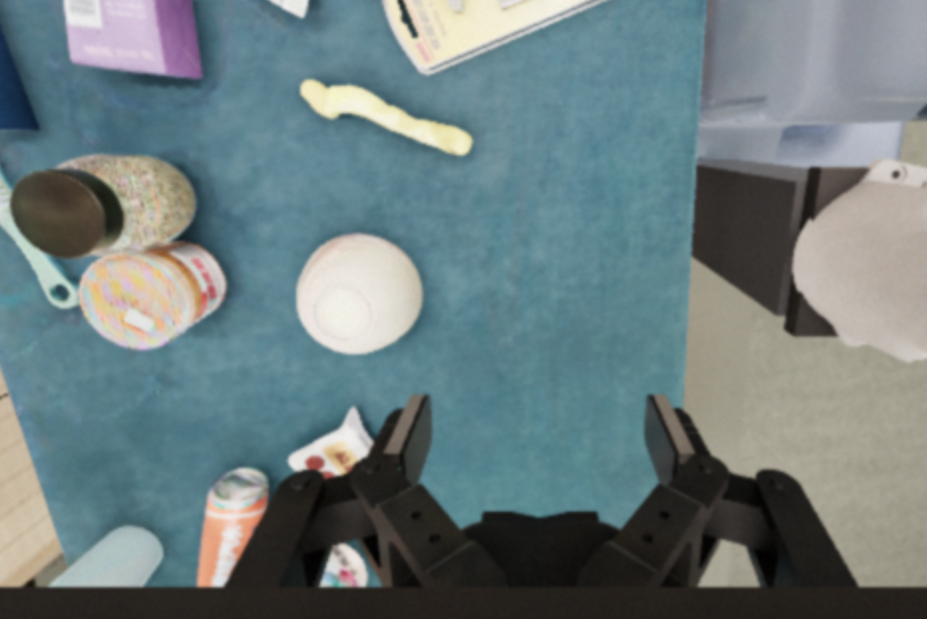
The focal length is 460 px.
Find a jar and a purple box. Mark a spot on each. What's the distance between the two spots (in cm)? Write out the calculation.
Jar: at (156, 221), depth ≈ 37.7 cm
Purple box: at (162, 16), depth ≈ 35.9 cm
Gap in the image plane ≈ 15.8 cm
Depth gap = 37.7 - 35.9 = 1.8 cm
Distance = sqrt(gap in the image plane^2 + depth gap^2) = sqrt(15.8^2 + 1.8^2) = 15.9 cm
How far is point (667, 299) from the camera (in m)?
0.478
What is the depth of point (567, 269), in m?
0.466
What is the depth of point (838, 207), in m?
0.431
